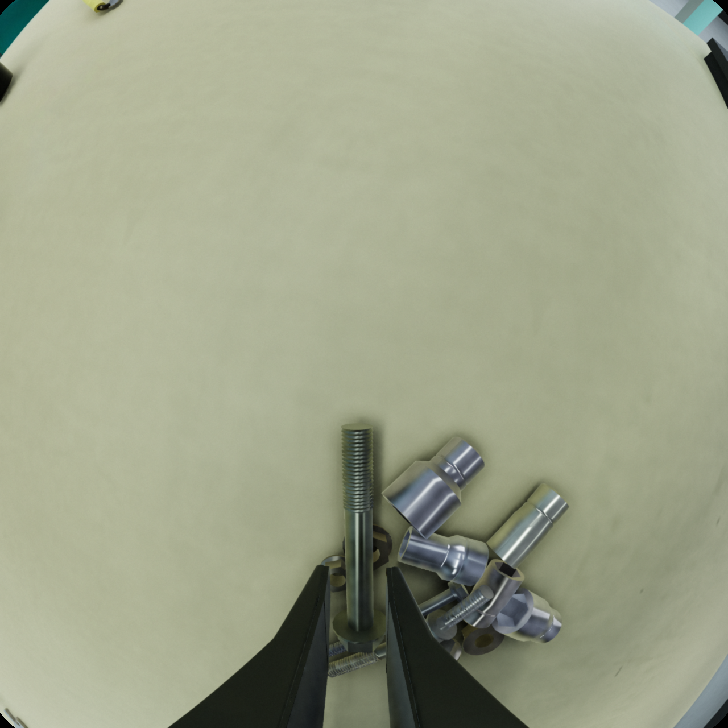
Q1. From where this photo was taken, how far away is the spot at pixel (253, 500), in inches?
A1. Looks like 3.7 inches.

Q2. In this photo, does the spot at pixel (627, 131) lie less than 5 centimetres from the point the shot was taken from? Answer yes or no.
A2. No.

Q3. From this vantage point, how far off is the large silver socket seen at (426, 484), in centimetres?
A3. Looks like 7.9 centimetres.

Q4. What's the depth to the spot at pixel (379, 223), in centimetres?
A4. 9.7 centimetres or so.

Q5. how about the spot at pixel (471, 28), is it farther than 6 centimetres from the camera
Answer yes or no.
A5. Yes.

